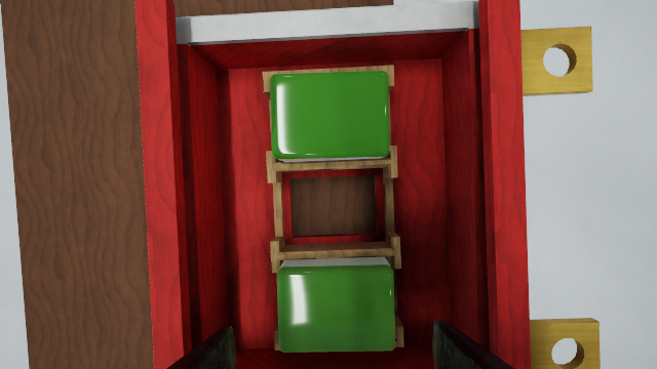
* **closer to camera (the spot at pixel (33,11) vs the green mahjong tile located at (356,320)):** the green mahjong tile located at (356,320)
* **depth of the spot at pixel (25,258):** 147 millimetres
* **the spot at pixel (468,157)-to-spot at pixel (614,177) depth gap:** 115 millimetres
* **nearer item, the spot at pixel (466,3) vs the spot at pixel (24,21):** the spot at pixel (466,3)
